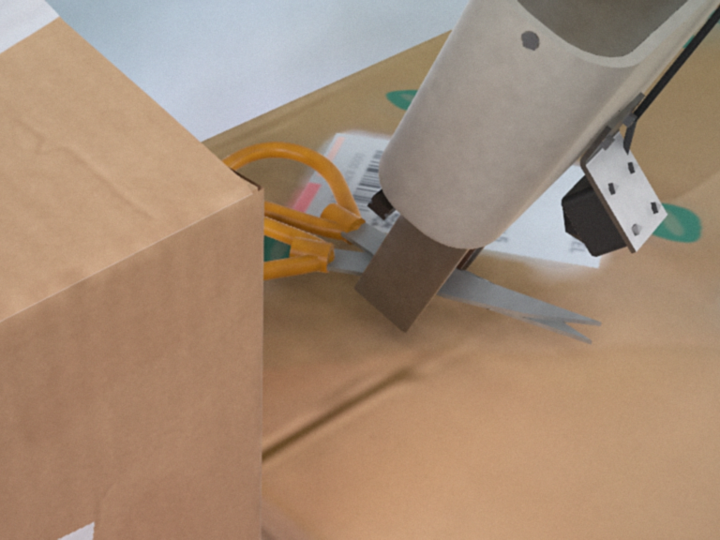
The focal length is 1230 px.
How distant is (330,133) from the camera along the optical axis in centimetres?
61.1

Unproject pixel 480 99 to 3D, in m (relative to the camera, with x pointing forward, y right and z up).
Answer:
(0.335, 0.033, 0.046)

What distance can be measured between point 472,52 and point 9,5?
0.419ft

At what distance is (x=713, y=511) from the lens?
0.422 meters

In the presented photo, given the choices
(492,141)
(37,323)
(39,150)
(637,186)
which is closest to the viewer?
(37,323)

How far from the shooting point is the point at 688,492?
429mm

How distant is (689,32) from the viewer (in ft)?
1.332

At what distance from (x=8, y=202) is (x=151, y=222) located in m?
0.026

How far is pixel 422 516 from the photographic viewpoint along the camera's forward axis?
16.25 inches

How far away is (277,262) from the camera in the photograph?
1.587 ft

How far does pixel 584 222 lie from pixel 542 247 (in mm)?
126

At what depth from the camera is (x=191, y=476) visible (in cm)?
26.0

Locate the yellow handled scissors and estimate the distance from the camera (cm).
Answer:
[367,238], 50.2 cm

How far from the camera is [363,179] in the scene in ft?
1.898

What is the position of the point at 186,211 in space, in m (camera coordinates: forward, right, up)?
(0.226, -0.032, 0.011)

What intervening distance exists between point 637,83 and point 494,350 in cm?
13.8

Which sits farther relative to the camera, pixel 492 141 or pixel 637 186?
pixel 637 186

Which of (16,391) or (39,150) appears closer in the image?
(16,391)
